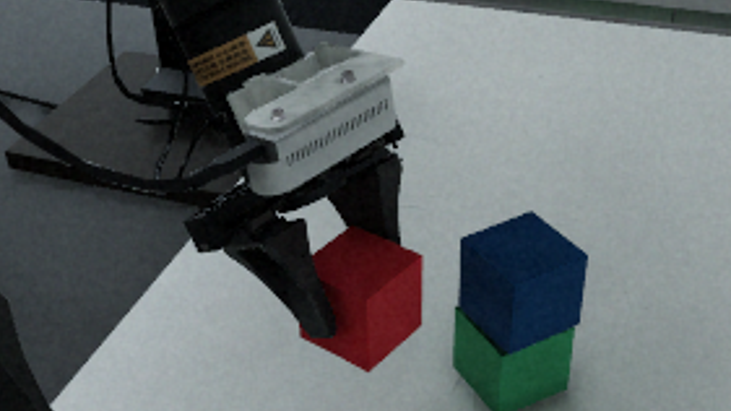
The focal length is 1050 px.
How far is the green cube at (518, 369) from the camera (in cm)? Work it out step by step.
True size ≈ 7.0 cm
Opposite edges: (452, 358), (569, 379)
Apparent size = √((569 − 452)² + (379 − 358)²) = 119 px
Depth = focal length × true size ÷ apparent size = 1050 × 7.0 ÷ 119 = 61.8 cm
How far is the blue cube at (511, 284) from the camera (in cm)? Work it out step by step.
True size ≈ 8.2 cm
Opposite edges: (458, 306), (587, 255)
Apparent size = √((587 − 458)² + (306 − 255)²) = 139 px
Depth = focal length × true size ÷ apparent size = 1050 × 8.2 ÷ 139 = 61.9 cm
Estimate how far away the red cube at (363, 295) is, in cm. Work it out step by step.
True size ≈ 7.0 cm
Opposite edges: (337, 356), (389, 239)
Apparent size = √((389 − 337)² + (356 − 239)²) = 128 px
Depth = focal length × true size ÷ apparent size = 1050 × 7.0 ÷ 128 = 57.4 cm
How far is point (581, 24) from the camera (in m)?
1.016
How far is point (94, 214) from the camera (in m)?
0.877
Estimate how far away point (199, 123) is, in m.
0.951
